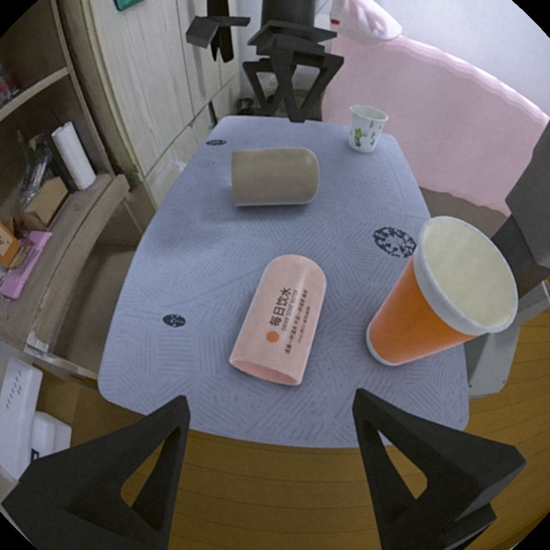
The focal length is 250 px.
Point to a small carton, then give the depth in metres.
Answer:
(45, 201), 0.394 metres

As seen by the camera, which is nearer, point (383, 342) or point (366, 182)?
point (383, 342)

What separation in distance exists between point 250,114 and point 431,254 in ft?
4.585

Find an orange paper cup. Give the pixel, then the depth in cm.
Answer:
[473, 294], 15.7 cm

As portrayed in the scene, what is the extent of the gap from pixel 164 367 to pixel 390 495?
21.8cm

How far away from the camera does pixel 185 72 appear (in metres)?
0.606

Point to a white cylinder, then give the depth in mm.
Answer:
(84, 170), 458 mm

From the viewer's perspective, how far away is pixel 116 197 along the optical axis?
53.6 centimetres

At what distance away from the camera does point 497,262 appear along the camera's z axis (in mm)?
132

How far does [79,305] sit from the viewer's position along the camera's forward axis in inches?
26.87

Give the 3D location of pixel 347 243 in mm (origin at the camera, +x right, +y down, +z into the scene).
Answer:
(91, -40, 303)

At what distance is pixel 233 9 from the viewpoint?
746 millimetres

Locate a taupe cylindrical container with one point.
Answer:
[272, 180]

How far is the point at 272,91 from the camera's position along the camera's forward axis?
0.873 meters

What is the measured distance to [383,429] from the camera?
0.231 ft

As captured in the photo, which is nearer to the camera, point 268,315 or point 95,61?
point 268,315

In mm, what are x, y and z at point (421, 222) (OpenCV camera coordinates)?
(223, -80, 331)

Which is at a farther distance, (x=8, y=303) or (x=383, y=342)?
(x=8, y=303)

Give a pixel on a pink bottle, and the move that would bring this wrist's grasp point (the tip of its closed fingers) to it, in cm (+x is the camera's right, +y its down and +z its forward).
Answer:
(265, 346), offset (-0.5, -0.8, 7.2)

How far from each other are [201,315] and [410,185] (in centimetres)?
39.7

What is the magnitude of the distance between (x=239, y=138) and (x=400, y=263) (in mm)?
375

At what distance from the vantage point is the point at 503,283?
12.6cm
